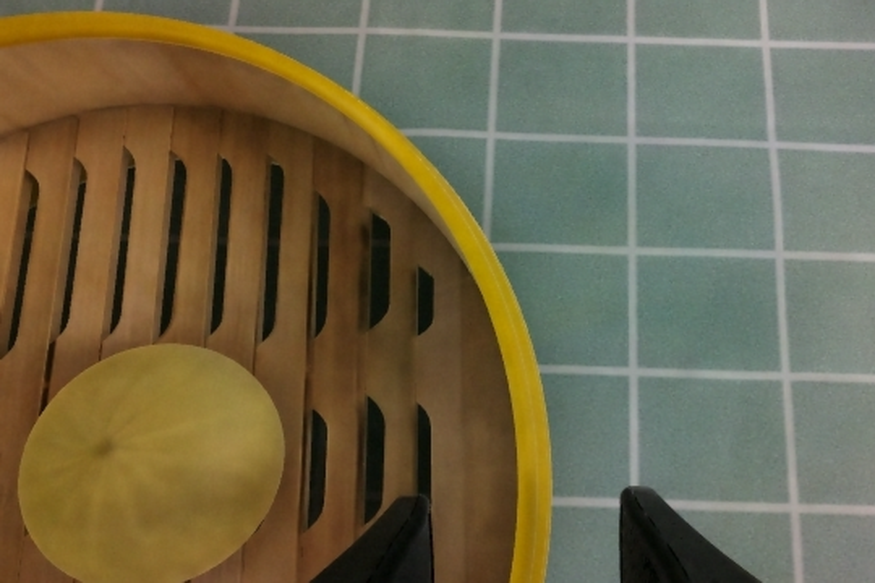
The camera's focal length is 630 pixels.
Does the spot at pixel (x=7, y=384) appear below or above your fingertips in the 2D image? above
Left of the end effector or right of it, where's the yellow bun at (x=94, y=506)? left
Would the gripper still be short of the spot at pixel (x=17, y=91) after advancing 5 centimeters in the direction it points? yes
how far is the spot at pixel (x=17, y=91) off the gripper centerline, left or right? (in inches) 5.3 left
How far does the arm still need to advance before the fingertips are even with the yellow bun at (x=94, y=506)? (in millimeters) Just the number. 9
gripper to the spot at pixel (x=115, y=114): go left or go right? left
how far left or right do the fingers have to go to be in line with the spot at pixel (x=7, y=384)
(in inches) 5.4 left
